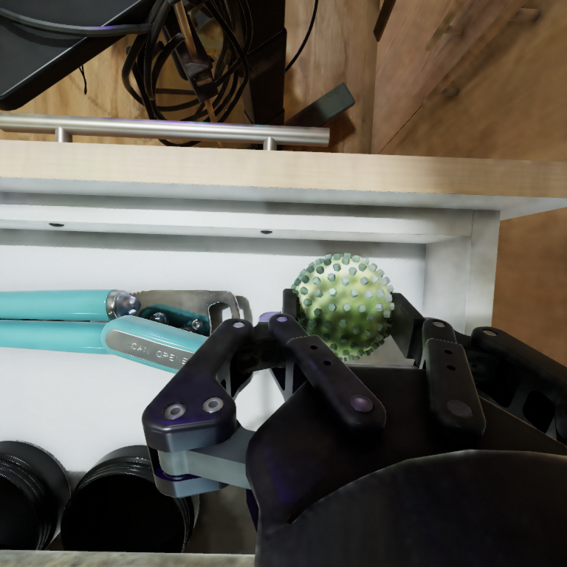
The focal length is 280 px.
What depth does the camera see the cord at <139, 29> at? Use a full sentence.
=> By my estimate, the cord at <139, 29> is 208 mm from the camera.
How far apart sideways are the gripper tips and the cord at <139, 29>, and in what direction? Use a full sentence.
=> Centering the tool tip on the cord at <139, 29> calls for a sideways translation of 143 mm to the left.
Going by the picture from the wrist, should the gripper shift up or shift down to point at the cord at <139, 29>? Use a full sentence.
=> Going by the hand-eye camera, the hand must shift toward the cord at <139, 29> up.
